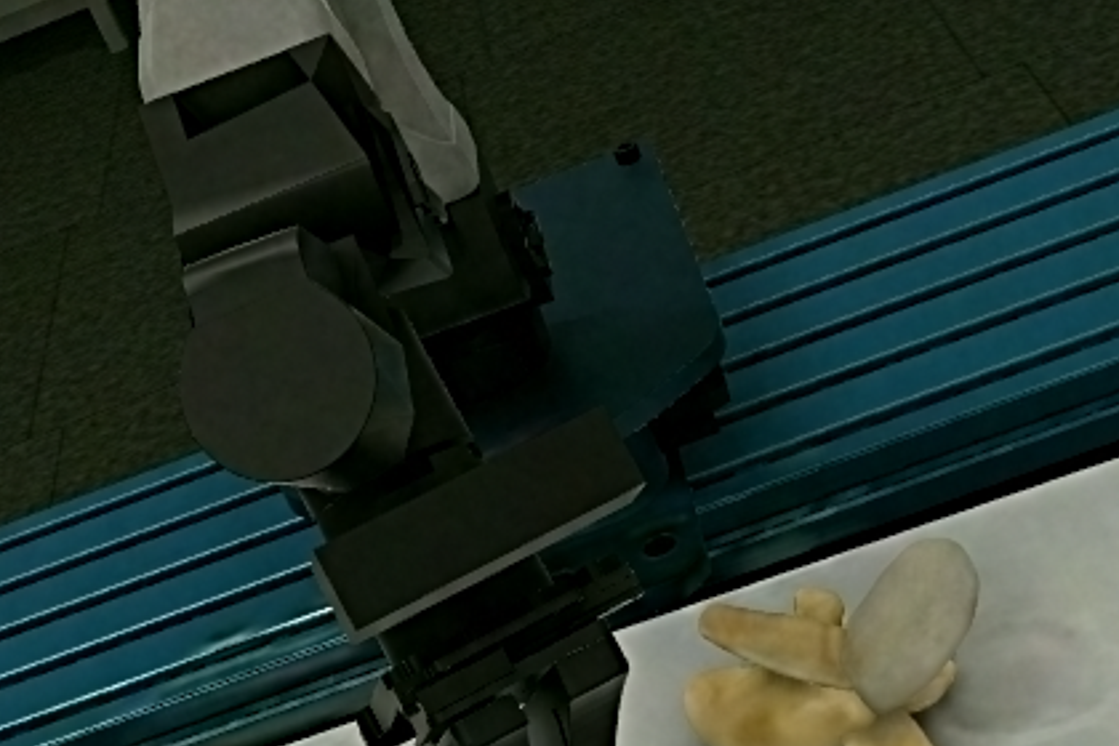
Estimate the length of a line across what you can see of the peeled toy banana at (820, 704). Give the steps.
Physical size ≈ 9.7 cm
Edge pixels: (685, 710), (937, 699)
Size in pixels = √((937 - 685)² + (710 - 699)²) = 252 px
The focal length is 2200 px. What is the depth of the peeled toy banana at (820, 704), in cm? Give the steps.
Distance from the camera = focal length × physical size / size in pixels = 2200 × 9.7 / 252 = 84.7 cm
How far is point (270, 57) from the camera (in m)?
0.687
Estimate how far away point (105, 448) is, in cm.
258.9
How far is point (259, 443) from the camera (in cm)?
60.8
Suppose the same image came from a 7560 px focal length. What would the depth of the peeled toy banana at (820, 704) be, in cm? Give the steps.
Distance from the camera = focal length × physical size / size in pixels = 7560 × 9.7 / 252 = 291.0 cm
